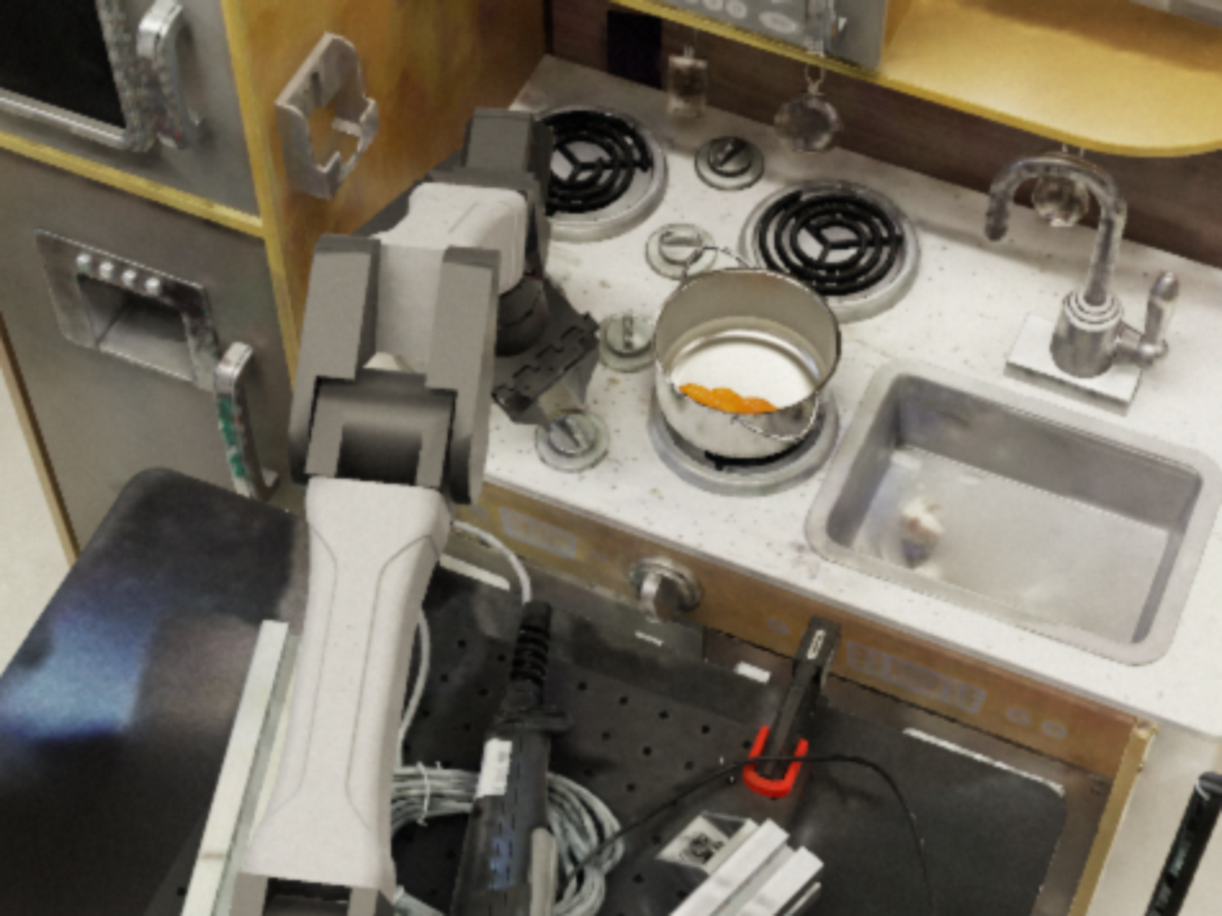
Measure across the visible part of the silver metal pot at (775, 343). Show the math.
Actual span ≈ 13.5 cm
Edges: (702, 447), (780, 273)
Span in the image = √((780 - 702)² + (447 - 273)²) = 191 px
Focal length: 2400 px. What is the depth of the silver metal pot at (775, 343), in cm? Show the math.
Depth = focal length × actual span / span in the image = 2400 × 13.5 / 191 = 169.6 cm
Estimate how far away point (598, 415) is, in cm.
167.5
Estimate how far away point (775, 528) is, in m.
1.620
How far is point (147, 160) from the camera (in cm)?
153.6
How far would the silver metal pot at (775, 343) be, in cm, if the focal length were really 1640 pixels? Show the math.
Depth = focal length × actual span / span in the image = 1640 × 13.5 / 191 = 115.9 cm
